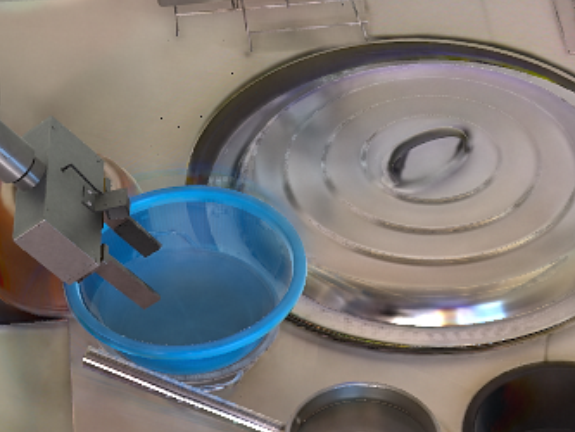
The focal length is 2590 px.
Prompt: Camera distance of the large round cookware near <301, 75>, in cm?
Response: The large round cookware near <301, 75> lies at roughly 348 centimeters from the camera.

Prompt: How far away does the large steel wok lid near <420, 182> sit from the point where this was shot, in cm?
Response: The large steel wok lid near <420, 182> has a depth from the camera of 321 centimeters.

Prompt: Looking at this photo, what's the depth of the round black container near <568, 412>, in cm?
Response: From the viewpoint of this photo, the round black container near <568, 412> is 311 centimeters away.

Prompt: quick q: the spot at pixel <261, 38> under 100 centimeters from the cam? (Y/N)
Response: N

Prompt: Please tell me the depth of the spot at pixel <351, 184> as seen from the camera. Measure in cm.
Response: The spot at pixel <351, 184> lies at roughly 322 centimeters from the camera.

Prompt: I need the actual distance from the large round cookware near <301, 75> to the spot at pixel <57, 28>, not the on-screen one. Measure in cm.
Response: Measured point to point, the large round cookware near <301, 75> and the spot at pixel <57, 28> are 35 centimeters apart.

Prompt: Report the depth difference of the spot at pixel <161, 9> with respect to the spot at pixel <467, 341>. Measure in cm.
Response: From the camera, the spot at pixel <161, 9> is more distant than the spot at pixel <467, 341> by 51 centimeters.

